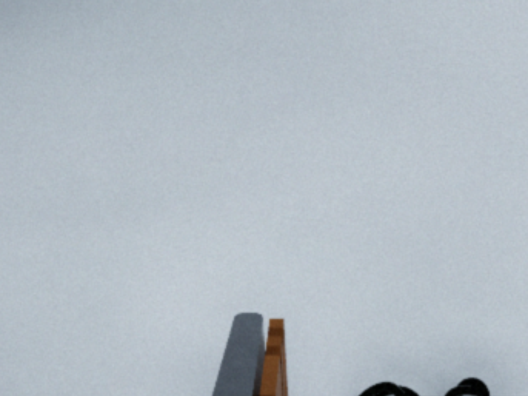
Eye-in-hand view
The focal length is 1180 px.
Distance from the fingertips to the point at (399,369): 5.0 cm.
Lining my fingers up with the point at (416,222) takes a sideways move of 0.2 cm left.
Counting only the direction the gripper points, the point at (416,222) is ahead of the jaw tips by 5.2 cm.
